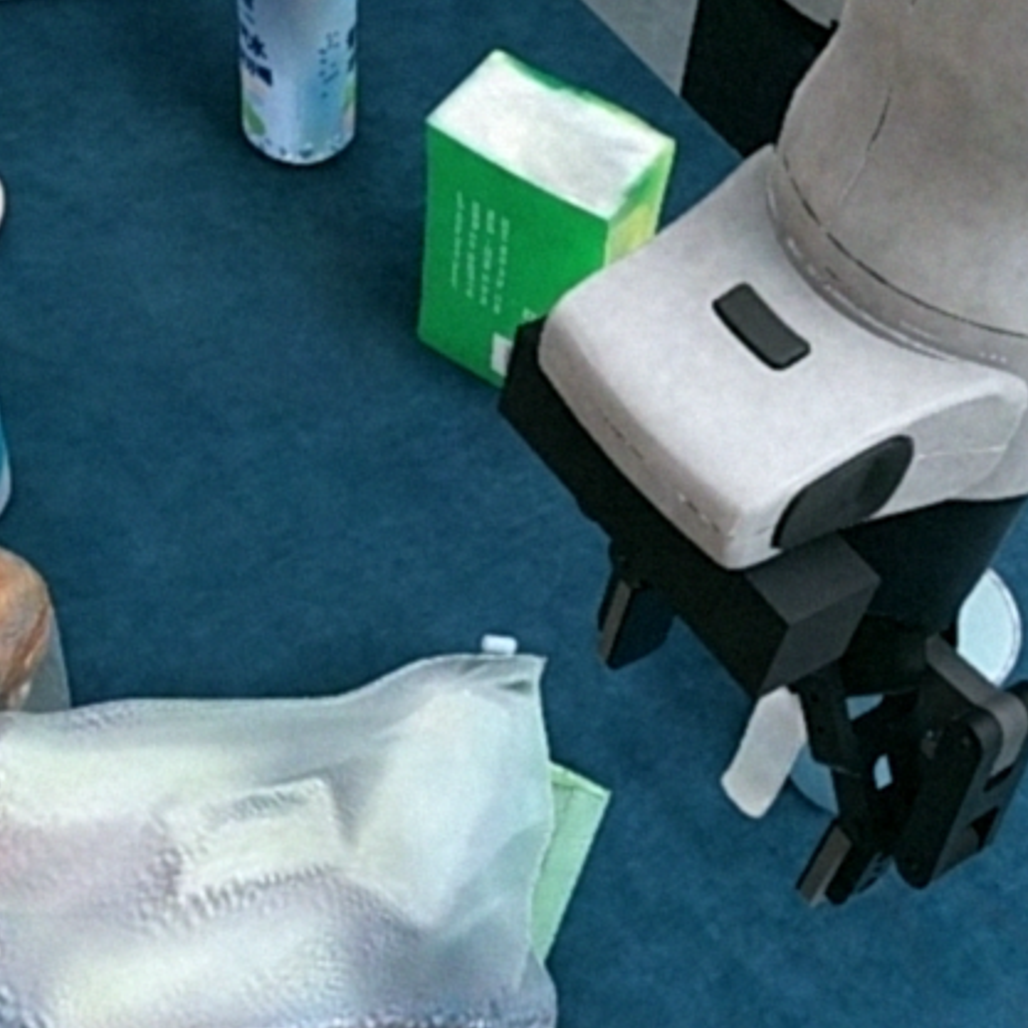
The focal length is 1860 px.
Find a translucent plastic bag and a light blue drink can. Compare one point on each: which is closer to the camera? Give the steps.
Translucent plastic bag: pixel (196, 930), depth ≈ 64.4 cm
Light blue drink can: pixel (282, 40), depth ≈ 87.8 cm
Compare the depths: 64.4 < 87.8
Closer to the camera: translucent plastic bag
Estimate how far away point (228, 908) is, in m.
0.647
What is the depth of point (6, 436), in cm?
82.2
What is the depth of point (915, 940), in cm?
74.6
